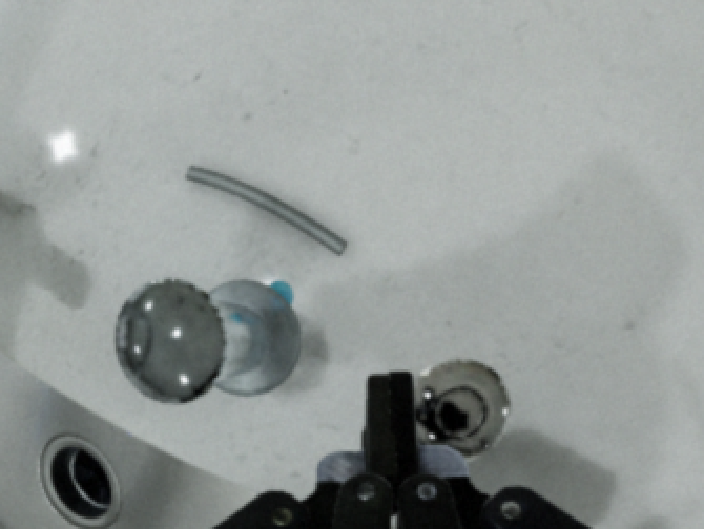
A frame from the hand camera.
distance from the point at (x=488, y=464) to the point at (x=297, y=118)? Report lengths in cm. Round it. ~19 cm
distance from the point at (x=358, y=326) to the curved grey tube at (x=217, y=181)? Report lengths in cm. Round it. ~9 cm
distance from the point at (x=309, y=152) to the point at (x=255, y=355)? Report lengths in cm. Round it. ~10 cm
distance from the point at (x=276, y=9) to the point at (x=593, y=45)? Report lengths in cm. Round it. ~18 cm
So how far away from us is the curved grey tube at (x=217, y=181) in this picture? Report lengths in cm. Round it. ~22 cm
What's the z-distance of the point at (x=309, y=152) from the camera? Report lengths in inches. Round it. ~9 in
